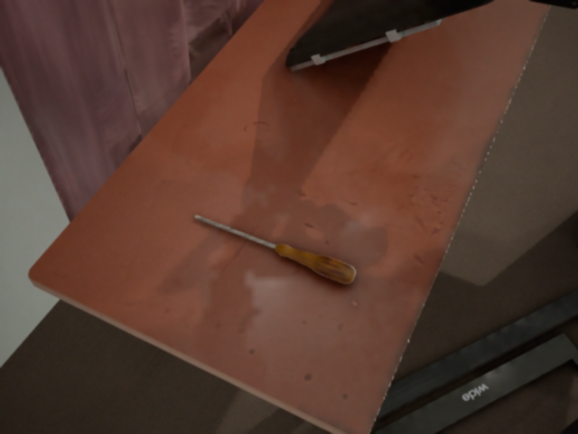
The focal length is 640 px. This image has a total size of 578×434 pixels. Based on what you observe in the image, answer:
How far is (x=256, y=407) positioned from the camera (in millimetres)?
1150

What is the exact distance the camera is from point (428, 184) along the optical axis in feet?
2.790

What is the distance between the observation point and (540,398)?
117.3cm

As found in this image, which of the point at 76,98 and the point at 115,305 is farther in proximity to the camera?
the point at 76,98

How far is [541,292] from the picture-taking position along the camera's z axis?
51.30 inches

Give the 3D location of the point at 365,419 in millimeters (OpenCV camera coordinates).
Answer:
(80, 210, 665)

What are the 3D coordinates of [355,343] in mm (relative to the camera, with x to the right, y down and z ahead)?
(74, 141, 715)

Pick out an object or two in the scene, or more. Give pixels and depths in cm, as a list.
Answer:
- yellow handled screwdriver (330,267): 74.5 cm
- long black bar (426,380): 116.6 cm

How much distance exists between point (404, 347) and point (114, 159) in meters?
0.527

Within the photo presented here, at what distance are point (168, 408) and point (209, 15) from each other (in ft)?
2.248

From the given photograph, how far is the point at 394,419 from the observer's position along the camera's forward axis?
3.752ft

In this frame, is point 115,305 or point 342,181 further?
point 342,181

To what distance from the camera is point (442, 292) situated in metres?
1.297

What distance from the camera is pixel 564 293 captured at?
130.3cm

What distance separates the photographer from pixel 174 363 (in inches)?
47.01

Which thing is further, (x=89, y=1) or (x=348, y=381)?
(x=89, y=1)

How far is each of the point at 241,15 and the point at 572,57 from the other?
3.355 feet

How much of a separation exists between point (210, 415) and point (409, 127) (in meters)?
0.617
